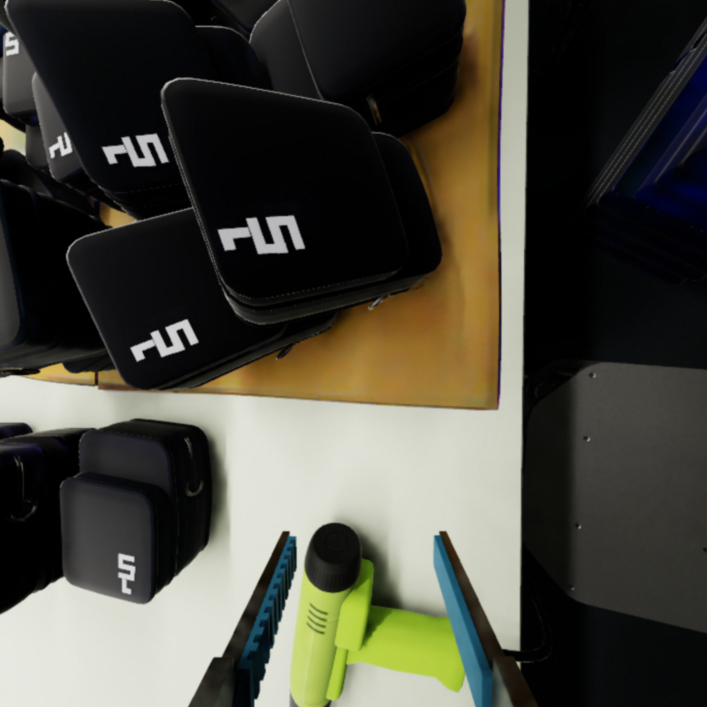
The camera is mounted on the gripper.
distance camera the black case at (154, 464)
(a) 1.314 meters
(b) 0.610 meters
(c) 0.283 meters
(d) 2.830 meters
c
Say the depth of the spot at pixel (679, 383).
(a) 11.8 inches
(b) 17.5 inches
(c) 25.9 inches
b
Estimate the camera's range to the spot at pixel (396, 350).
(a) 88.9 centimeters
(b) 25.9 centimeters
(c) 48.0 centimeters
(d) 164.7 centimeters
b
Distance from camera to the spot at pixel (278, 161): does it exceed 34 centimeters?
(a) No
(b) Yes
a
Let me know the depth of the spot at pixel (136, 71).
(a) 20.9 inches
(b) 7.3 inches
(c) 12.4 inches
b
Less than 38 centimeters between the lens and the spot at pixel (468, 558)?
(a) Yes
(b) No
a
